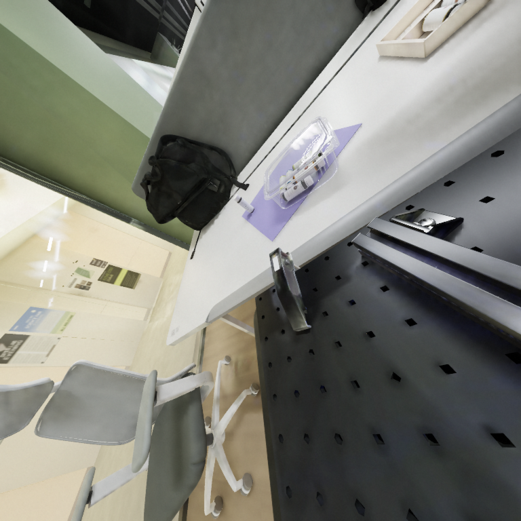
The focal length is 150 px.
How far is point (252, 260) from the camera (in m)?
0.428
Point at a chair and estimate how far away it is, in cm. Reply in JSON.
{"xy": [171, 465], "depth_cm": 72.2}
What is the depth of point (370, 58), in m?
0.419
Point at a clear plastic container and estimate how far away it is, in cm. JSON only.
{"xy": [317, 138], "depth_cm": 31.6}
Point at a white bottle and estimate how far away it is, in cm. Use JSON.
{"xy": [436, 16], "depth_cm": 28.0}
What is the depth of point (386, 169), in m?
0.255
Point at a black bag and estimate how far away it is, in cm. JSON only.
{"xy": [177, 165], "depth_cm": 67.4}
